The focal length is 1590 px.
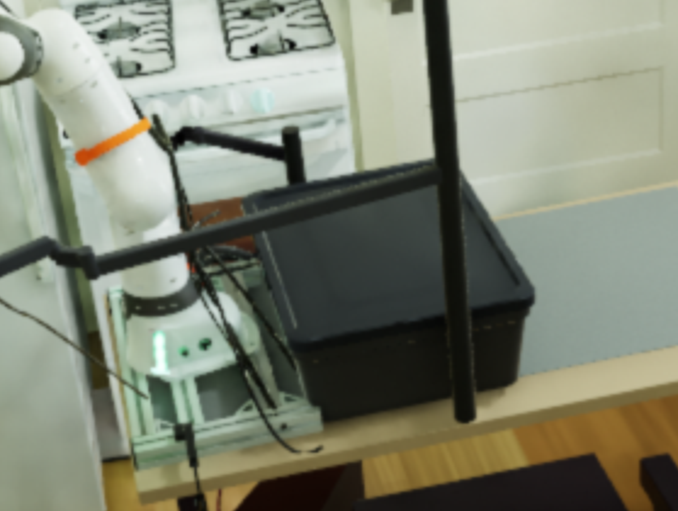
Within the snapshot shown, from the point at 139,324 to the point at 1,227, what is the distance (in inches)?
26.31

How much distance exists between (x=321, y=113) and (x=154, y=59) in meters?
0.408

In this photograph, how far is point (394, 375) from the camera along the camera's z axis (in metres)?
2.460

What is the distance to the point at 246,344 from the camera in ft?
8.587

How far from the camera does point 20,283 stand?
3170mm

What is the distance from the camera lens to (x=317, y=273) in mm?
2555

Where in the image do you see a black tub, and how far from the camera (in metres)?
[341,395], 2.459 metres

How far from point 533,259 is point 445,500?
1.839ft

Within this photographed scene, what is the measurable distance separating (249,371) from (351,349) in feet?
0.643

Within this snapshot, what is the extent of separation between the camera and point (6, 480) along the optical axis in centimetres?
338.9

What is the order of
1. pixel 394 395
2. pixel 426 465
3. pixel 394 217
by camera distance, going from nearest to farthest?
pixel 394 395, pixel 394 217, pixel 426 465

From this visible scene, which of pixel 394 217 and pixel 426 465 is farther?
pixel 426 465

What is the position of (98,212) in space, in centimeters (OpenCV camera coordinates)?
(-52.1, -9.2, 341.4)

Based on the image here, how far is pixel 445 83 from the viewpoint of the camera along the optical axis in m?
2.172

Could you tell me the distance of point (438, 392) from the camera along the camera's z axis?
2.499 m

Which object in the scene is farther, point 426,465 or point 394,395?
point 426,465

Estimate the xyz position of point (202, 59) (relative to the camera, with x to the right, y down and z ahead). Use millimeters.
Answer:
(-292, -420, 3388)

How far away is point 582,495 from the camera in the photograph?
3097 mm
